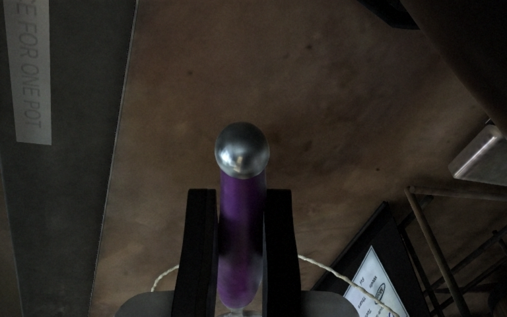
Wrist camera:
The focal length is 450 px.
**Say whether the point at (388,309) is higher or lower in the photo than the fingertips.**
lower

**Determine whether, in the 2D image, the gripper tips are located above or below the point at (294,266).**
above

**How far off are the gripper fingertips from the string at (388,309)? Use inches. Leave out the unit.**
6

